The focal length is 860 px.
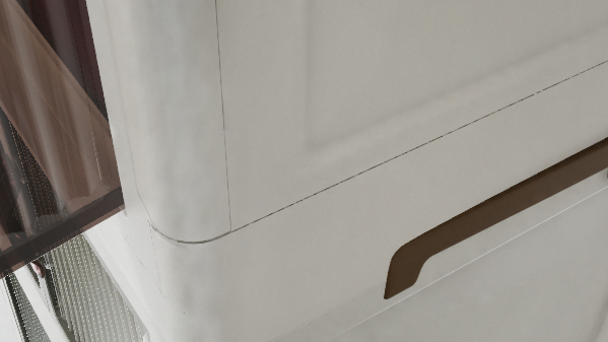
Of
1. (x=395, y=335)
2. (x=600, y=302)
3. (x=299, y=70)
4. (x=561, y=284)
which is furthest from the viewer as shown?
(x=600, y=302)

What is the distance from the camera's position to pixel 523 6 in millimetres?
276

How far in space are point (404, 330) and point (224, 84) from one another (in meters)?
0.183

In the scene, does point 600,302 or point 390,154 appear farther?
point 600,302

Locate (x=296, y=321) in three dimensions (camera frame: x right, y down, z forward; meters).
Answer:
(-0.003, 0.053, 0.305)

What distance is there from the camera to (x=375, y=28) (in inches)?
9.51

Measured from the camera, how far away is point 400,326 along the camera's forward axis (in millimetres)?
360

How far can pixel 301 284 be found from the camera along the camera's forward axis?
11.53 inches

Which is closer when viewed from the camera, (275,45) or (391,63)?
(275,45)

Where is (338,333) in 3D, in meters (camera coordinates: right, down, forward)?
(0.013, 0.062, 0.327)

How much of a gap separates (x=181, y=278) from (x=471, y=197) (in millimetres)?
120

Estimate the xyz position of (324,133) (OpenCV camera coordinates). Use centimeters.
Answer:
(0.6, -1.1, 25.6)

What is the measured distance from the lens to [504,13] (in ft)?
0.894

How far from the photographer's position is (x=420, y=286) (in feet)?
1.128

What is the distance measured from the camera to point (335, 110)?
25.3 centimetres

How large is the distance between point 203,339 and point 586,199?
201 millimetres

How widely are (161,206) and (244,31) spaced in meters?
0.061

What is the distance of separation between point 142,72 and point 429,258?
16.2 cm

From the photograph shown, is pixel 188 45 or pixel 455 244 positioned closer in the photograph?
pixel 188 45

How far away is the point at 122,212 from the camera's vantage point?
286 millimetres

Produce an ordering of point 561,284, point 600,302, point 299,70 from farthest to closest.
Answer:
point 600,302, point 561,284, point 299,70

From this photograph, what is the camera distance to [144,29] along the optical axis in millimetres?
202

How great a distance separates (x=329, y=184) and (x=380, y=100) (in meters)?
0.030
